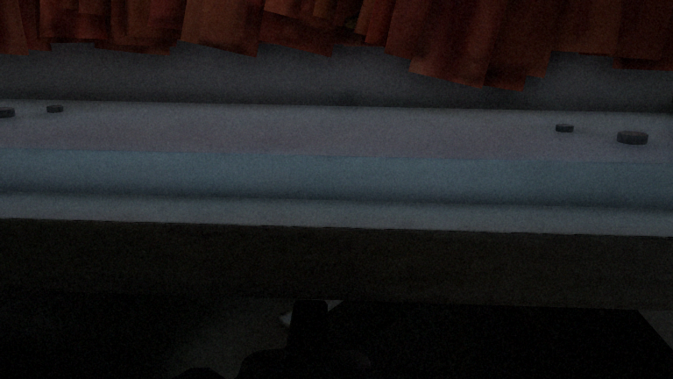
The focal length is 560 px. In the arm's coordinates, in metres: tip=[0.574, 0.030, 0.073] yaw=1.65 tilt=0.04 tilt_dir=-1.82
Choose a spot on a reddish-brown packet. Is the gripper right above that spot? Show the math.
Reddish-brown packet: at (403, 14)
Spot straight below the gripper: (317, 286)
Gap right in the image ≈ 0.031 m
Gap up in the image ≈ 0.102 m
Image right, in the arm's axes = (cos(yaw), sin(yaw)) = (cos(1.65), sin(1.65)) = (-0.079, 0.997)
Image up, in the arm's axes = (-sin(yaw), cos(yaw)) = (-0.997, -0.079)
Move = gap right × image right + gap up × image up = 0.031 × (-0.079, 0.997) + 0.102 × (-0.997, -0.079) = (-0.104, 0.023) m
New position = tip + move = (0.574, 0.030) + (-0.104, 0.023) = (0.470, 0.053) m
Distance to move = √((-0.104)² + 0.023²) = 0.107 m
Lined up (within 0.02 m)? 0.107 ≥ 0.02, so no
